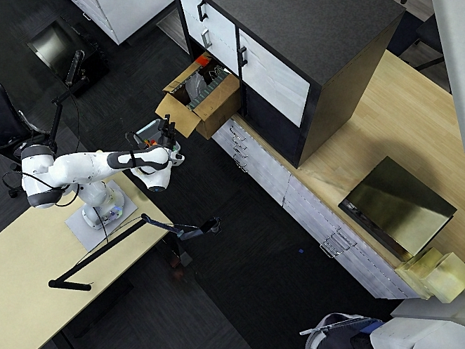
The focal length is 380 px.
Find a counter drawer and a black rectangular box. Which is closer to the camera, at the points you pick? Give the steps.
Counter drawer: pixel (303, 213), depth: about 221.5 cm
Black rectangular box: pixel (402, 218), depth: about 156.7 cm
Depths: 156.7 < 221.5
Answer: black rectangular box
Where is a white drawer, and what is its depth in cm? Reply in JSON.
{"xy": [225, 55], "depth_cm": 159.8}
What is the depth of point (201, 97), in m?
1.770
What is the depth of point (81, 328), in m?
2.350
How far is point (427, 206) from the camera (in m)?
1.568
